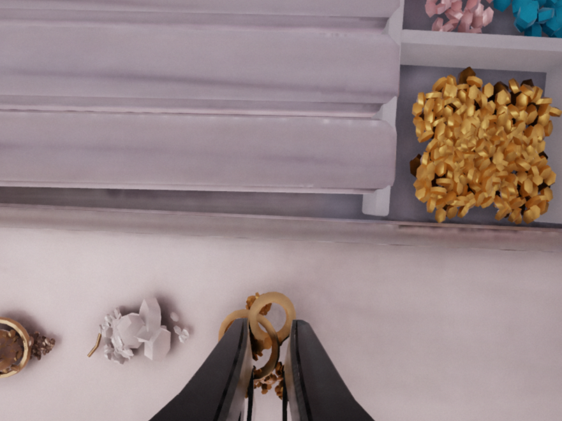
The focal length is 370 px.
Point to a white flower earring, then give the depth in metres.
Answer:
(125, 334), 0.110 metres

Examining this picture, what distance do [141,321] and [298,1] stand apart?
0.330 ft

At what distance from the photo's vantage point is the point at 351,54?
96 mm

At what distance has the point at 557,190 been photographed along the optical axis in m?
0.105

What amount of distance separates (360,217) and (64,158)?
0.273 feet

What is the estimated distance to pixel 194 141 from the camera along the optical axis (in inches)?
3.79

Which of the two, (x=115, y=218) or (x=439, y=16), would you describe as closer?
(x=115, y=218)

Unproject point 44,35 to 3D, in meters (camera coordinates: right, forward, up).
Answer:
(-0.061, 0.096, 0.045)

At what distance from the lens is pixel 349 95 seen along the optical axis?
97 mm

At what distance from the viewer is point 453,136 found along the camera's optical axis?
10.1 centimetres

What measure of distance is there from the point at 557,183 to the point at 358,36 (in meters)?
0.068

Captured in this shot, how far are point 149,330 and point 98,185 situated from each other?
4.6cm

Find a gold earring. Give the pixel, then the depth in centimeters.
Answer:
(6, 346), 11.3 centimeters

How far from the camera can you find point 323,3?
0.096 metres

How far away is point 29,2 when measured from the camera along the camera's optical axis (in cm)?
9.6

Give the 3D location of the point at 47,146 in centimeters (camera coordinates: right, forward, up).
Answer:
(-6.0, 9.6, 1.7)

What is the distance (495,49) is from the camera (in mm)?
99
